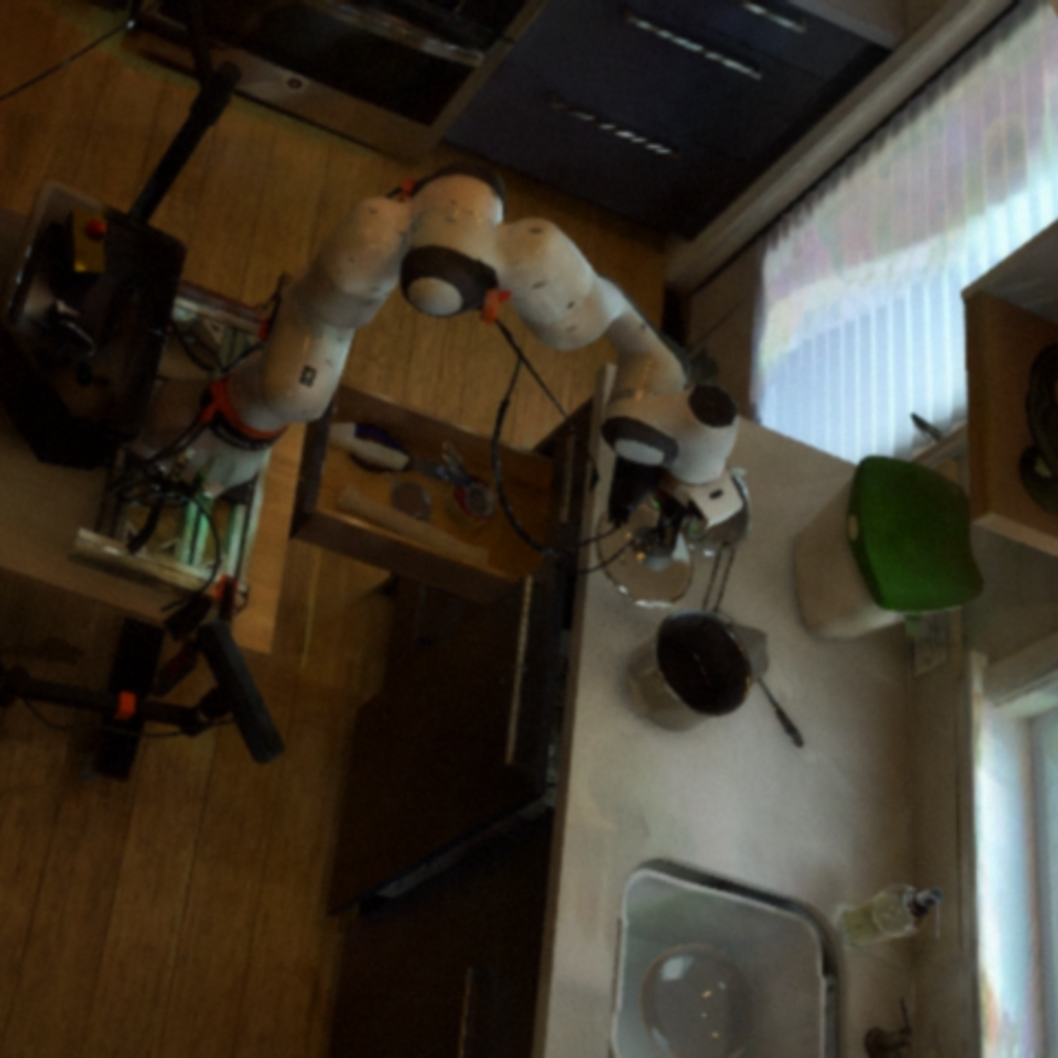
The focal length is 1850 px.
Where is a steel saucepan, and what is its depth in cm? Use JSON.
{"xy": [702, 677], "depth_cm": 289.4}
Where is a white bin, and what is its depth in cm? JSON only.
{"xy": [884, 514], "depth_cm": 291.0}
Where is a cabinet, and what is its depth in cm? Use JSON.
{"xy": [395, 992], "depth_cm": 307.9}
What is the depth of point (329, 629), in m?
3.743
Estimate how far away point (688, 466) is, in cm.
251.9
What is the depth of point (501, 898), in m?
2.834
